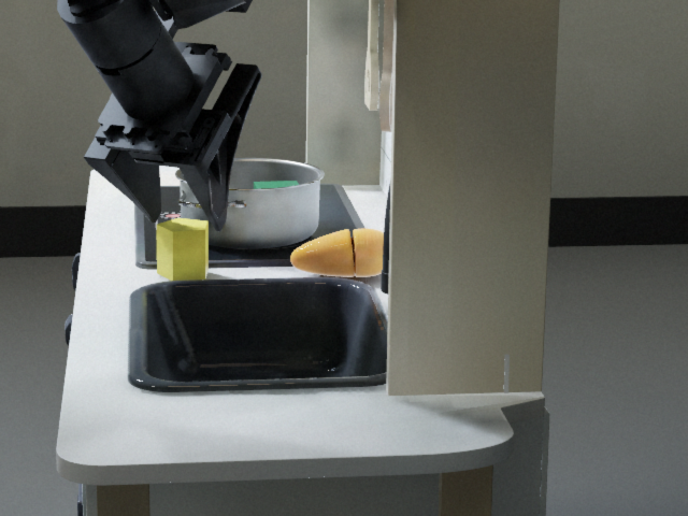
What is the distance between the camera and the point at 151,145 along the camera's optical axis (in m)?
1.293

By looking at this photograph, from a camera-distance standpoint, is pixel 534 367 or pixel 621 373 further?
pixel 621 373

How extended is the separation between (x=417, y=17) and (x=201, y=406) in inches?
10.53

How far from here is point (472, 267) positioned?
43.52 inches

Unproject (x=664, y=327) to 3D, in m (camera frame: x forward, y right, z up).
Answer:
(3.158, 0.558, -0.121)

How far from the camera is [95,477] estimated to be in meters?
1.008

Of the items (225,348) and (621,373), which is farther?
(621,373)

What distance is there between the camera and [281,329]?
135.4cm

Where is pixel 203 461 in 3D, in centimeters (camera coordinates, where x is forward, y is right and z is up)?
(101.3, -7.8, -11.4)

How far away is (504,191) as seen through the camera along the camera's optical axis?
43.11 inches

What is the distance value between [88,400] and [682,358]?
2.012m

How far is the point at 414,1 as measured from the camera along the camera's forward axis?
3.470 feet

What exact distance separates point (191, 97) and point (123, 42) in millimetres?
78

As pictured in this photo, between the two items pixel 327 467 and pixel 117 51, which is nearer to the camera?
pixel 327 467

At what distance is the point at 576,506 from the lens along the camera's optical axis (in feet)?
7.803

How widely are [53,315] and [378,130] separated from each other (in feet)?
5.305

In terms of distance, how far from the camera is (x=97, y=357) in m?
1.191
